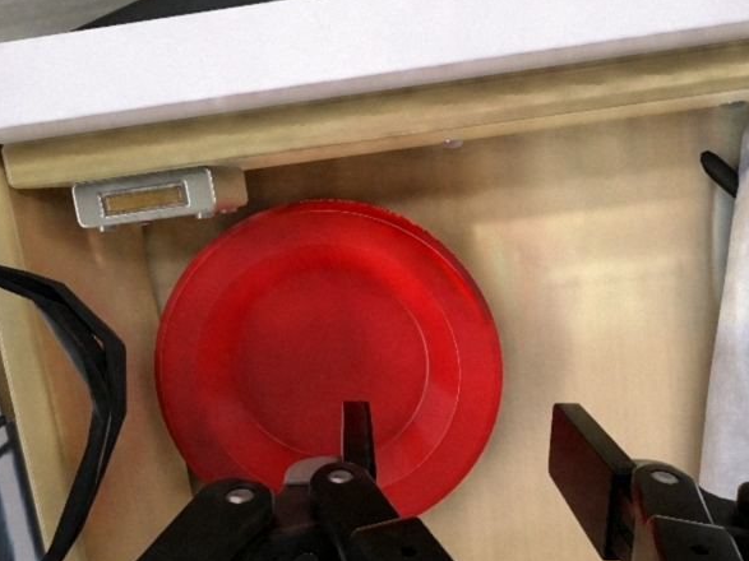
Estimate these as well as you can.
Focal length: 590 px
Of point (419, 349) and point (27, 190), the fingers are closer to point (419, 349).
